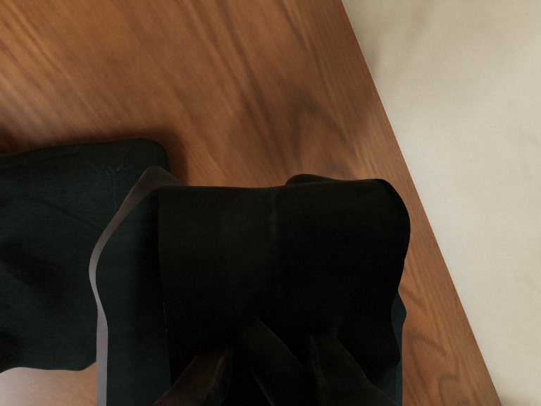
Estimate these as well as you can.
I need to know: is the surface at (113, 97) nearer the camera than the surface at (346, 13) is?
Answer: yes
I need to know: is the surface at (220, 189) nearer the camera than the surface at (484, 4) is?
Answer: yes
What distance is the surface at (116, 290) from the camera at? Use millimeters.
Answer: approximately 85 millimeters
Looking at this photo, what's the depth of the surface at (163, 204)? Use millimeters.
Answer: approximately 81 millimeters
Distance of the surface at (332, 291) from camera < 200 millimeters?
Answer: yes
